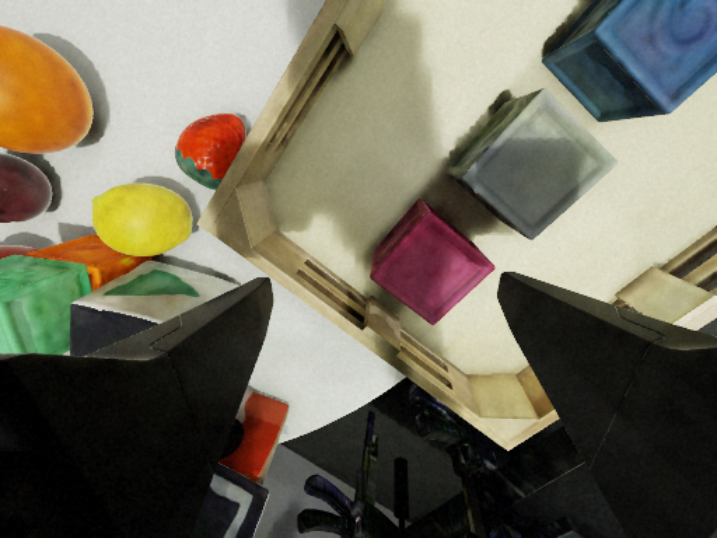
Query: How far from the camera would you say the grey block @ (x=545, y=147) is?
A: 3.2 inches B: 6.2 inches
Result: B
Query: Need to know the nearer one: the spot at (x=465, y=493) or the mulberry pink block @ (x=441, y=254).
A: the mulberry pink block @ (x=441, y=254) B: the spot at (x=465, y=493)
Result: A
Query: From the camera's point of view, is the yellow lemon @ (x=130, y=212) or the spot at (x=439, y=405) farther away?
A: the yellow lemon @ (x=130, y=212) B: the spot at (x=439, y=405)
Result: B
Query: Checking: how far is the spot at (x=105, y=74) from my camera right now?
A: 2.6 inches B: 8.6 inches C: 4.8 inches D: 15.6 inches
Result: B
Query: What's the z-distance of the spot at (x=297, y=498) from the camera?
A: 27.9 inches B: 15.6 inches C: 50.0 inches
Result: C
